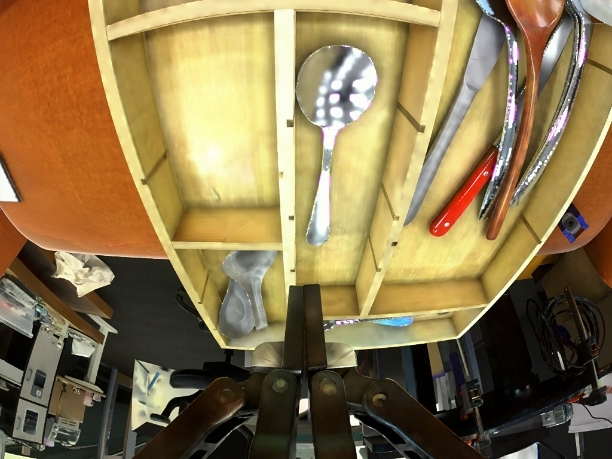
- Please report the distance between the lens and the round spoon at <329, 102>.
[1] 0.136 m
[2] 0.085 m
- [1] 0.136 m
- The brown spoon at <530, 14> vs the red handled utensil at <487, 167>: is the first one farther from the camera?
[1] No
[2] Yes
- [1] No
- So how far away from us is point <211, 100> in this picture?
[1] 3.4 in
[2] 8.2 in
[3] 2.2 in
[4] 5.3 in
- [4] 5.3 in
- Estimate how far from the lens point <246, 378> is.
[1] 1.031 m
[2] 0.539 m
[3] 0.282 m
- [1] 1.031 m
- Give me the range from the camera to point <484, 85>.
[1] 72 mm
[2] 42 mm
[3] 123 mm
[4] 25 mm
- [3] 123 mm
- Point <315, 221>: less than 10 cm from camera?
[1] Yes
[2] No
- [2] No
